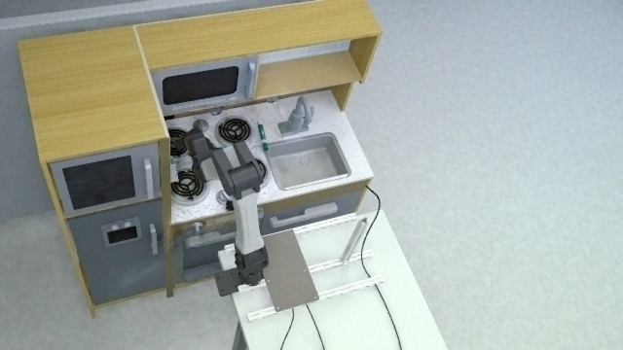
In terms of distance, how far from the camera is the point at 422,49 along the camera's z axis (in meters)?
3.39

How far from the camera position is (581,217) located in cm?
298.2

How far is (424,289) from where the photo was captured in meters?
2.65

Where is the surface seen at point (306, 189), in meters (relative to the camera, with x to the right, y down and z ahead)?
(-0.017, 0.046, 2.093)

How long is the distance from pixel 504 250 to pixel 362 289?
1.16 meters

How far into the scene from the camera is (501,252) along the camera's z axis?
2807mm

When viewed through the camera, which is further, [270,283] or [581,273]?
[581,273]

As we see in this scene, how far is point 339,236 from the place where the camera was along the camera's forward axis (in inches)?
77.37

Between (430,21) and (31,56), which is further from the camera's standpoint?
(430,21)

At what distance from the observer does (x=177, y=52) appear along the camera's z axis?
5.644 feet

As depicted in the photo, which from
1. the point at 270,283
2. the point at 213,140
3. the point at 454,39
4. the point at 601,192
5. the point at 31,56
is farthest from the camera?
the point at 454,39

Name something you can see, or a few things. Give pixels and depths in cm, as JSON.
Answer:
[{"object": "tap spout", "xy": [303, 100], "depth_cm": 203.9}, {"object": "gray appliance door", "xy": [118, 257], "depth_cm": 201.3}, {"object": "microwave door", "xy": [193, 93], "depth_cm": 183.9}, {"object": "freezer door", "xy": [103, 174], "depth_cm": 160.4}]

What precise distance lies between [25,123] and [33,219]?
1.998 ft

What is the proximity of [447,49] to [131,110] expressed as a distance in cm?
222.5

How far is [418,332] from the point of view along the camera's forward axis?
1843mm

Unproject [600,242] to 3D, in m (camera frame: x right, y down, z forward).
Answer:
(1.312, 0.308, 2.924)

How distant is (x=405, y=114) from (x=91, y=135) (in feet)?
6.18

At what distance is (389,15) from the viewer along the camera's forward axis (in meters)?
3.48
